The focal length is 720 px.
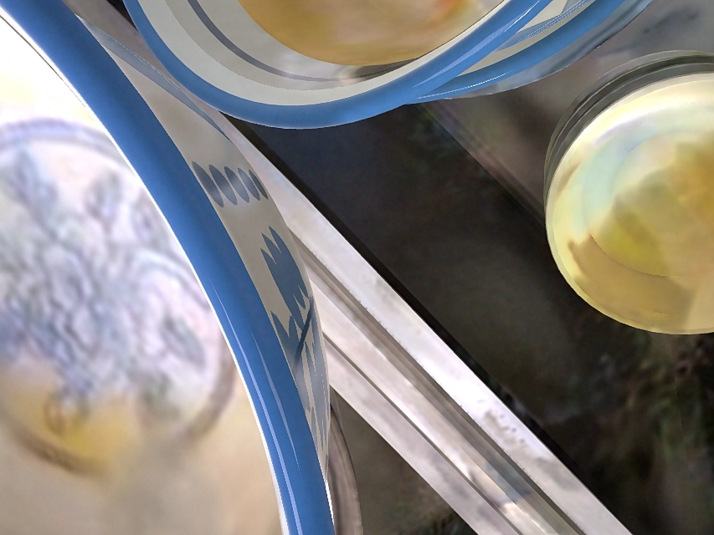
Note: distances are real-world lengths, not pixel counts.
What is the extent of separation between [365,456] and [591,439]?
10.45 inches

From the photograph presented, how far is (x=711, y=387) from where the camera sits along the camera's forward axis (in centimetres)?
37.0

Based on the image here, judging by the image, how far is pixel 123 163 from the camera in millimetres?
170

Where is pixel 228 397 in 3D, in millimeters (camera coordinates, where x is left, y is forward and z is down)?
(32, 179, 32)

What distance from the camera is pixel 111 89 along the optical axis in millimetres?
73

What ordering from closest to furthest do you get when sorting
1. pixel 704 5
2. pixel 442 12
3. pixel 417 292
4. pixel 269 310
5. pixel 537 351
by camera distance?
pixel 269 310
pixel 442 12
pixel 417 292
pixel 537 351
pixel 704 5

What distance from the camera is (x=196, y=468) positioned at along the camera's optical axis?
7.38 inches

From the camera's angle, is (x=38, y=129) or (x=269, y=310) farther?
(x=38, y=129)

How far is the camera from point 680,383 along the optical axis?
39.4 centimetres

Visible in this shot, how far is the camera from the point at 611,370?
353 millimetres

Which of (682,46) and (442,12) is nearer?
(442,12)

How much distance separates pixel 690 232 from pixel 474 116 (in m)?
0.141

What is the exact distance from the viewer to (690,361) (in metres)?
0.410

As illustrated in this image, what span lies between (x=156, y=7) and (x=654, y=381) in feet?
1.013

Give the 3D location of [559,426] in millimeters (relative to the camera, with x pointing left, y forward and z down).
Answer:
(-76, 275, 60)

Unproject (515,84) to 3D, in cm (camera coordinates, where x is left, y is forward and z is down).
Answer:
(-7.5, 34.7, -8.7)

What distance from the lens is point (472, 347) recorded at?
26.9cm

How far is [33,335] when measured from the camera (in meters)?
0.197

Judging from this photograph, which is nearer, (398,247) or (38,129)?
(38,129)

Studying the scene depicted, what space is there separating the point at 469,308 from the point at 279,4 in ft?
0.448

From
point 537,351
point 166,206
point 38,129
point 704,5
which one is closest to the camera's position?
point 166,206

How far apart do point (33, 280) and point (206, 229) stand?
0.452 ft

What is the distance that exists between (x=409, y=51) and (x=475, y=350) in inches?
4.55
